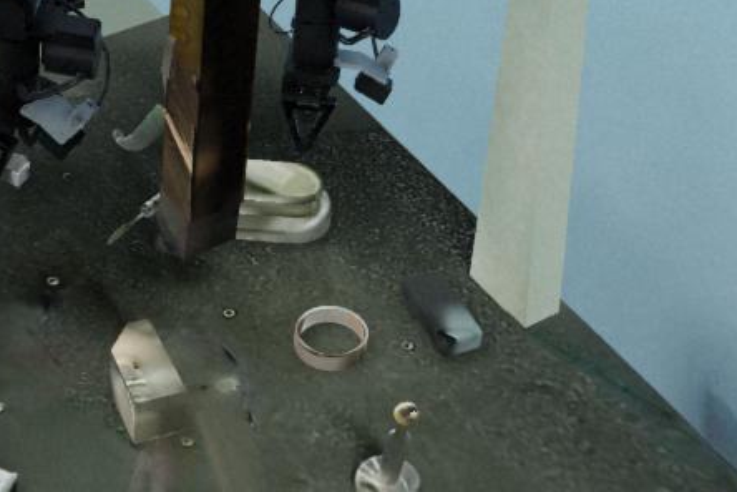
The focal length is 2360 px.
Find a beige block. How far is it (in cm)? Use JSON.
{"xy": [145, 391], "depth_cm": 257.9}
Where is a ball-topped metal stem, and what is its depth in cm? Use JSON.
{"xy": [387, 471], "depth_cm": 255.4}
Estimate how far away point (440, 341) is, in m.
2.75
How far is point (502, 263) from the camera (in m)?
2.82
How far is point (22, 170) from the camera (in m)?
2.91
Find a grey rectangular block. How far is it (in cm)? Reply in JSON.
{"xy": [449, 336], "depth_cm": 275.6}
